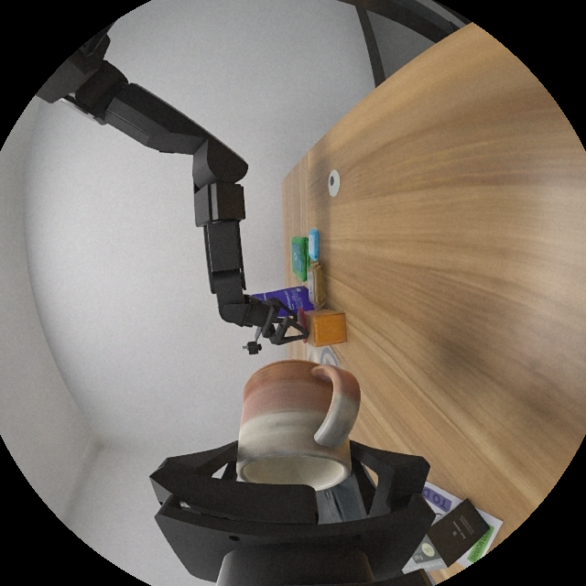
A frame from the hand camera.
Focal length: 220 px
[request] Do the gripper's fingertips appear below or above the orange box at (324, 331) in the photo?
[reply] below
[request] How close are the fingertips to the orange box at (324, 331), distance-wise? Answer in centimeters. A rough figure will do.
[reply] 35
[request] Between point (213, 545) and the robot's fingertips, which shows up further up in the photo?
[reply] the robot's fingertips
